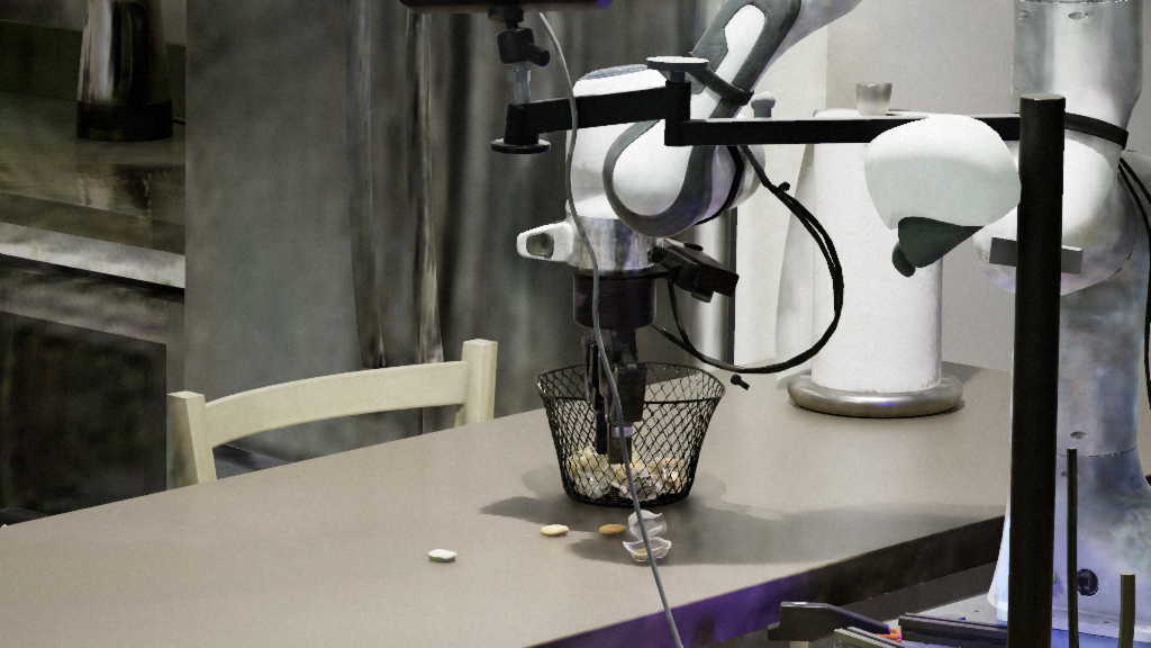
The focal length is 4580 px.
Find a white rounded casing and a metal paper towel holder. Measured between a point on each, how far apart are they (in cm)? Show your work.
White rounded casing: at (977, 190), depth ≈ 345.1 cm
Metal paper towel holder: at (945, 396), depth ≈ 470.9 cm
Offset across the image ≈ 19.2 cm
Depth offset = 470.9 - 345.1 = 125.8 cm
Total distance = √(offset across the image² + depth offset²) = √(19.2² + 125.8²) = 127.3 cm
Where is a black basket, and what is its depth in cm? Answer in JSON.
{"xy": [661, 502], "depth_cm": 428.2}
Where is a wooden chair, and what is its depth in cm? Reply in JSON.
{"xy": [316, 399], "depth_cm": 479.2}
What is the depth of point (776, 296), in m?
5.018
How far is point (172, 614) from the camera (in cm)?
386.7
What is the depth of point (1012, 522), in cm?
354.9
